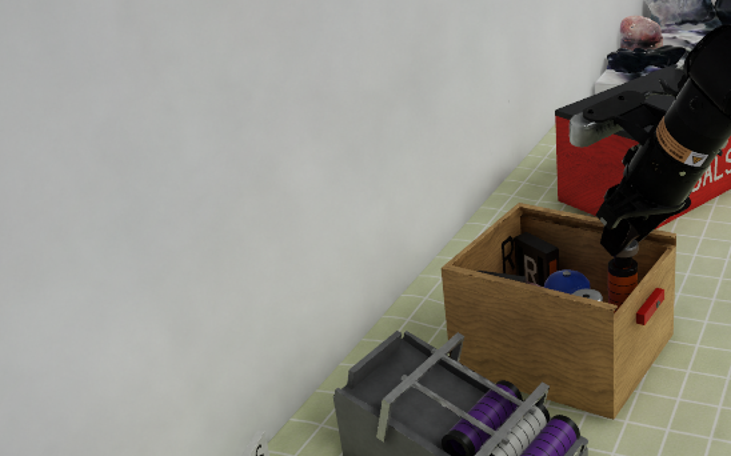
The real-world distance between the spot at x=452, y=334 and the spot at x=290, y=324 is approximately 16.1 centimetres.
In this image, the depth of the spot at x=452, y=334 is roughly 93.6 centimetres.
Going straight from the spot at x=672, y=403 to the rack located at x=388, y=420 covers 28.1 centimetres.
The estimated depth of the rack located at x=388, y=420 from the camera is 79.6 centimetres.
